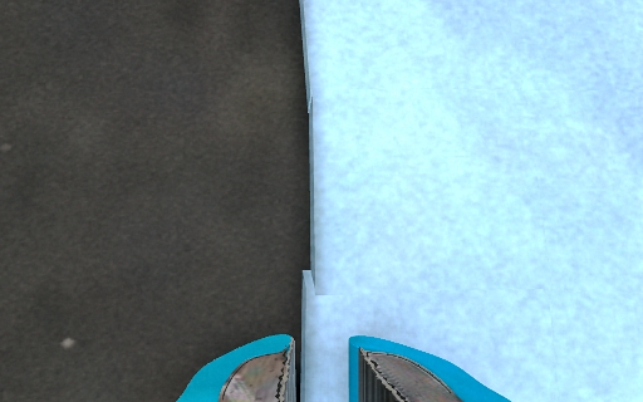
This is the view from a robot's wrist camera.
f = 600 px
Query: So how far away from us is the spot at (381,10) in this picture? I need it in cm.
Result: 21.3 centimeters.
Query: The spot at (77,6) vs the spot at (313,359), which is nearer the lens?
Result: The spot at (313,359).
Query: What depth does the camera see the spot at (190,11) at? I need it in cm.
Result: 21.5 centimeters.
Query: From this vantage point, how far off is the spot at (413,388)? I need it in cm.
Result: 13.2 centimeters.
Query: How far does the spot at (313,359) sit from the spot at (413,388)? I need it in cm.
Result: 5.0 centimeters.
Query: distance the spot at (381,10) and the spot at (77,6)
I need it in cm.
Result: 10.8 centimeters.
